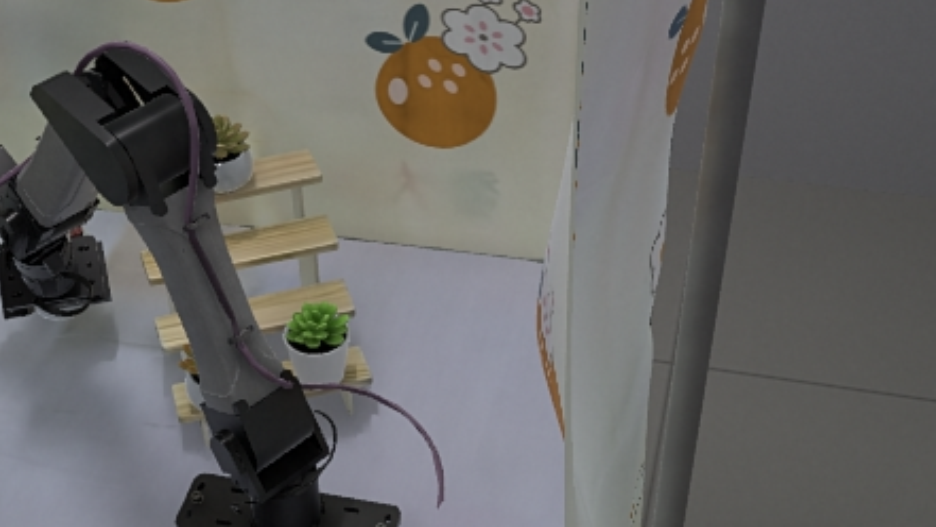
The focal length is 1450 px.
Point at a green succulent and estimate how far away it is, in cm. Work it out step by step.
Pixel: (327, 341)
Opposite edges: (284, 343), (348, 343)
Apparent size = 348 − 284 = 64 px
Physical size ≈ 6.2 cm
Distance = focal length × physical size / apparent size = 1450 × 6.2 / 64 = 140.5 cm
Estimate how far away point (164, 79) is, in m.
1.16
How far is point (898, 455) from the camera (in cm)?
240.5
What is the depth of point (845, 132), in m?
2.86
